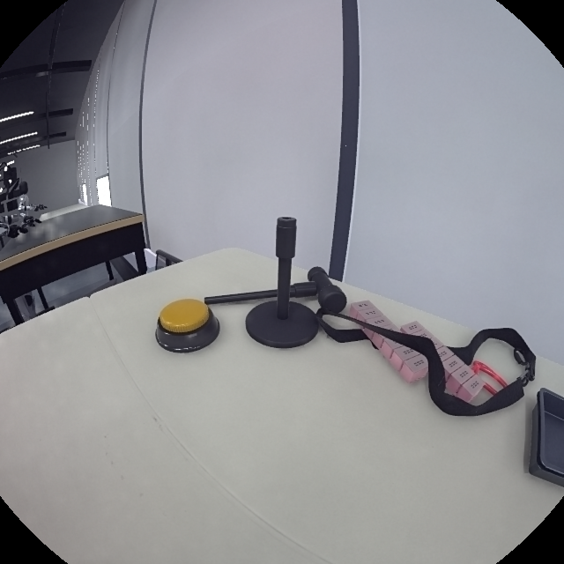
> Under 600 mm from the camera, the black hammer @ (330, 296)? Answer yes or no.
yes
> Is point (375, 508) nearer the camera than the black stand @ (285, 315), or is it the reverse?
Looks like point (375, 508).
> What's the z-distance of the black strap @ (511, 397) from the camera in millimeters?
166 mm, roughly.
